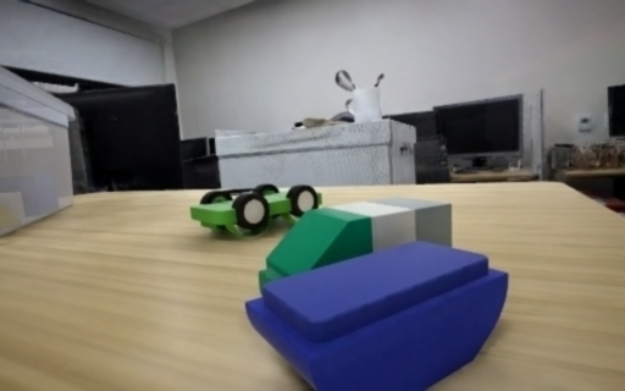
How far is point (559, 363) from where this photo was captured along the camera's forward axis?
86mm

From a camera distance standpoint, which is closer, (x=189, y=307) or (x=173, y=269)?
(x=189, y=307)

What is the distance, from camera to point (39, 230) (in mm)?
343

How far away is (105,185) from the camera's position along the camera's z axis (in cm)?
107.7

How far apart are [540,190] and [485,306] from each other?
34.1cm

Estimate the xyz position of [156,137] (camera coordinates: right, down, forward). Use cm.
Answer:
(-47.6, -17.7, 106.4)

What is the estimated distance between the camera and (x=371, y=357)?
70mm

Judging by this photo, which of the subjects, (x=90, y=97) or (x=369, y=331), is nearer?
(x=369, y=331)

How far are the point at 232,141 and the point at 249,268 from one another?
2.608 feet

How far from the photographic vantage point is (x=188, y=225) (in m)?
0.311

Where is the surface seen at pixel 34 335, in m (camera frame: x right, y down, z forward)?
(-0.097, 0.049, 0.122)

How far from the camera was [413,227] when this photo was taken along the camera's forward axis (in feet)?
0.423

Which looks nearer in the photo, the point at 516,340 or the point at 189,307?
the point at 516,340

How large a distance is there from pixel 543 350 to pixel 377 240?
0.055 m

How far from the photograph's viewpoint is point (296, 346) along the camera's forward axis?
66 millimetres

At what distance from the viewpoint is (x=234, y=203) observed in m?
0.236

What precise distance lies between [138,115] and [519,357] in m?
1.154

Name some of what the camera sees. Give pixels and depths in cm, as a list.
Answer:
- green toy car (219, 202): 27.2 cm
- white mug (369, 106): 82.9 cm
- dark blue toy block (371, 308): 7.2 cm
